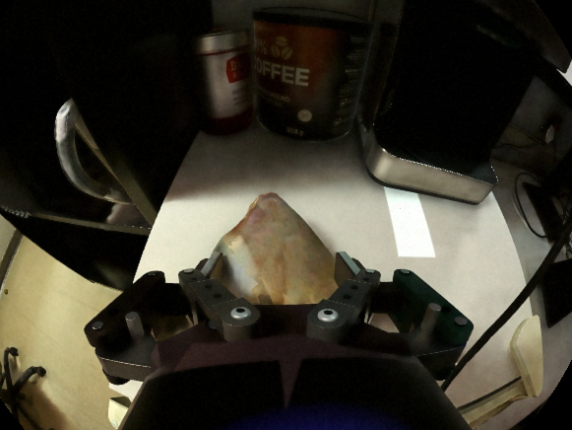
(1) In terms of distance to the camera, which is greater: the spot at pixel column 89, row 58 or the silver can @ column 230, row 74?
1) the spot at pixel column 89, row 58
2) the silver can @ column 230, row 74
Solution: 2
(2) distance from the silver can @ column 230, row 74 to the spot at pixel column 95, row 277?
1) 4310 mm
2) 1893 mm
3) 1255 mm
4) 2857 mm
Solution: 3
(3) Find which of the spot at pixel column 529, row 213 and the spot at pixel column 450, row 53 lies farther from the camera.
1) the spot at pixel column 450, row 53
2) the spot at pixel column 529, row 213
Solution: 2
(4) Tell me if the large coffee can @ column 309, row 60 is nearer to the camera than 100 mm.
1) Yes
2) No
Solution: 2
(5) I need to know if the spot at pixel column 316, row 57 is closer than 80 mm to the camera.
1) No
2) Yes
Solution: 1
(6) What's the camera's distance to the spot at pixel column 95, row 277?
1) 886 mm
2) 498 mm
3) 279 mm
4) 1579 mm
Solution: 1
